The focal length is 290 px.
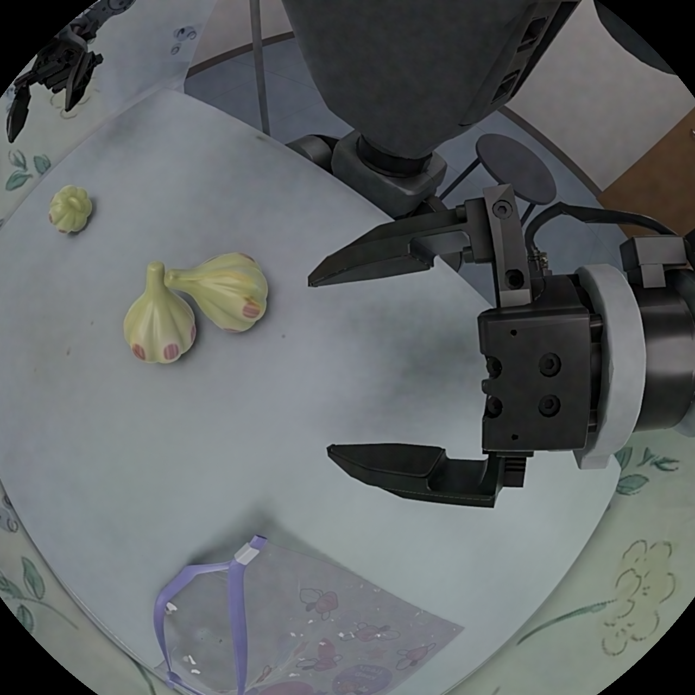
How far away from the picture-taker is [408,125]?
183 millimetres

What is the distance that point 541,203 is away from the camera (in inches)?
27.52

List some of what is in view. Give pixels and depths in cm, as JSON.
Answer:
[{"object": "clear zipper bag", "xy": [279, 634], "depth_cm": 13.1}, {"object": "garlic bulb", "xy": [150, 340], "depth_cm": 17.8}]

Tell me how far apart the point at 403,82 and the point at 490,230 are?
154mm

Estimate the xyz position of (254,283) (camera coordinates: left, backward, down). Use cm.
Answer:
(6.4, -19.5, -4.4)

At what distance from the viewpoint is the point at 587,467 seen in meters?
0.066

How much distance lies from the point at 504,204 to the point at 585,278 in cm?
3.3

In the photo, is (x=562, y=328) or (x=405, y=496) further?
(x=405, y=496)

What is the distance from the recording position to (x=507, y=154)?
715 mm

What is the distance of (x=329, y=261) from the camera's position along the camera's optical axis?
11.1 centimetres

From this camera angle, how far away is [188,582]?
0.566 ft

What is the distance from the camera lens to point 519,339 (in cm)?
6.1

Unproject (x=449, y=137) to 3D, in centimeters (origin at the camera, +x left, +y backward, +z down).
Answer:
(-8.2, -18.4, -16.8)

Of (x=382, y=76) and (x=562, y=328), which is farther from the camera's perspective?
(x=382, y=76)

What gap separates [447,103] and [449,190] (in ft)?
3.474

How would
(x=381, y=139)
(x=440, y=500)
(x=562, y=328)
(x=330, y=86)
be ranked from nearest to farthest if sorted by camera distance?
(x=562, y=328) → (x=440, y=500) → (x=330, y=86) → (x=381, y=139)

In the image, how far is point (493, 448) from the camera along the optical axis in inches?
2.63

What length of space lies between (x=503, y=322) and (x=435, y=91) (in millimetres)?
174
